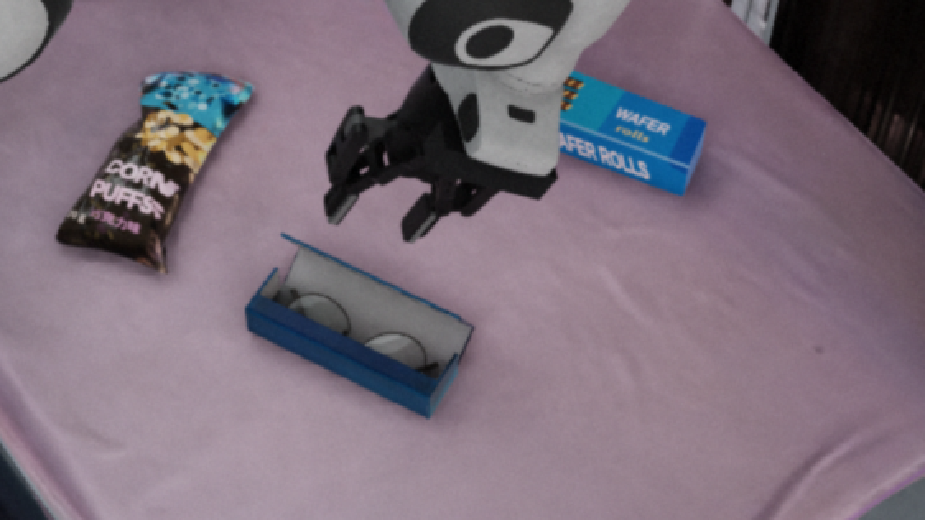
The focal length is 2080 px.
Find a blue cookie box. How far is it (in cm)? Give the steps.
Pixel: (629, 135)
Edge pixels: (612, 170), (640, 96)
Size in pixels = √((640 - 612)² + (170 - 96)²) = 79 px
Real size ≈ 6.5 cm
Distance from the camera = focal length × real size / size in pixels = 2080 × 6.5 / 79 = 171.1 cm
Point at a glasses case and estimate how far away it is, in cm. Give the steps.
Pixel: (441, 326)
Edge pixels: (265, 280), (457, 374)
Size in pixels = √((457 - 265)² + (374 - 280)²) = 214 px
Real size ≈ 16.9 cm
Distance from the camera = focal length × real size / size in pixels = 2080 × 16.9 / 214 = 164.3 cm
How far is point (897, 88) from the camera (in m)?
1.94
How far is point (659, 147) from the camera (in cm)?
167.3
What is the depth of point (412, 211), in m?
1.56
